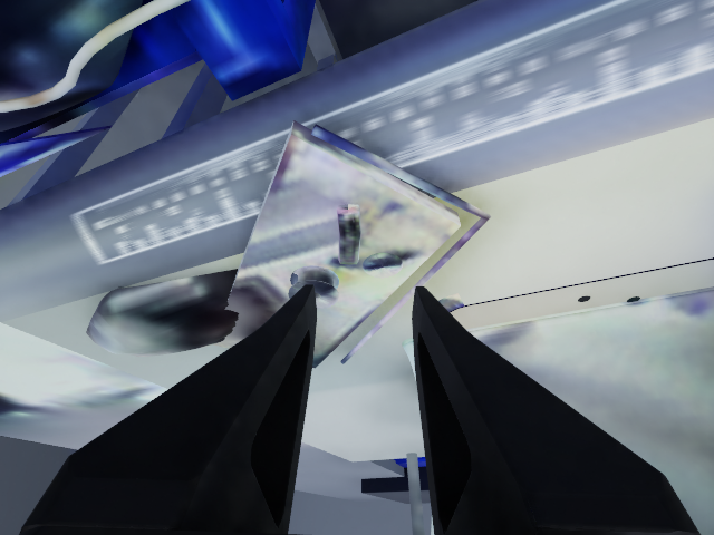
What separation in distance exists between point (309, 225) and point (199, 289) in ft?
0.23

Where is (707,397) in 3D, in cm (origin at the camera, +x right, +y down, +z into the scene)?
(15.0, 5.6, 15.1)

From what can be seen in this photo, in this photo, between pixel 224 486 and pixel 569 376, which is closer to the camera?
pixel 224 486

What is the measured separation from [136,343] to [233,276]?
0.06 meters

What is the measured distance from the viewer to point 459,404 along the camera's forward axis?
65mm

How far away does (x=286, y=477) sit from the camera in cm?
8.8

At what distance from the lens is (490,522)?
0.169ft

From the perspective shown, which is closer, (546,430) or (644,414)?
(546,430)

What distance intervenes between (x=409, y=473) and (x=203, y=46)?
0.53 metres

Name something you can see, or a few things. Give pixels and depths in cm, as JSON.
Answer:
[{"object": "flat rectangular slab", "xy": [309, 211], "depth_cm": 11.7}]

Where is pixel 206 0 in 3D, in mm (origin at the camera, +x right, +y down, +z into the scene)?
(-44, -79, 105)

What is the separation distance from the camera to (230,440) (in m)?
0.05

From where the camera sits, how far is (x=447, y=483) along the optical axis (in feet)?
0.29

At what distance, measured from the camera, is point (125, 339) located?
0.548 ft

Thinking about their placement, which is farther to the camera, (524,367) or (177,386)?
(524,367)

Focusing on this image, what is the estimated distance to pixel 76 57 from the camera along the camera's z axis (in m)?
0.09

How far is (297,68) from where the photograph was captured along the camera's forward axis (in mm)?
120
